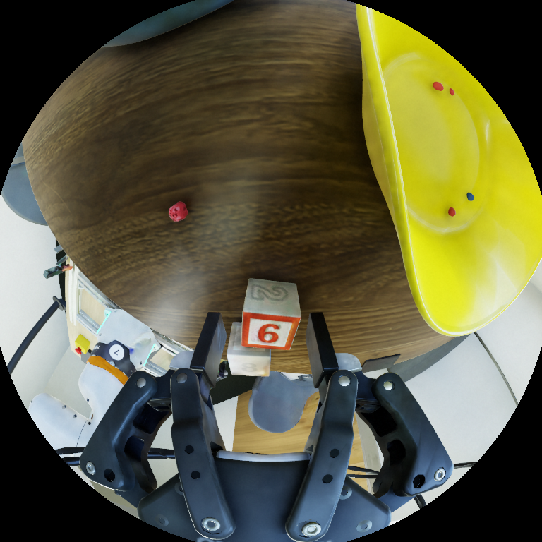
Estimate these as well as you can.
how much to nudge the hand left or right for pixel (243,254)
[centimetres]
left by 1.3 cm
Approach-axis distance from fingertips to pixel (274,239), please.
A. 2.0 cm
B. 3.0 cm
A
For alignment with pixel (163,113), how should the TCP move sideways and vertically in the tool frame?
A. right by 5.2 cm and up by 11.8 cm
B. right by 5.2 cm and down by 11.8 cm
C. left by 5.2 cm and up by 11.8 cm
D. left by 5.2 cm and down by 11.8 cm
C
How far in the gripper's pointing direction does pixel (243,254) lie beyond the fingertips? [centimetres]
2.0 cm
Tell me how far into the scene pixel (163,113) sits, measured from the camera.
A. 6.5 cm
B. 28.6 cm
C. 13.6 cm
D. 59.8 cm
A
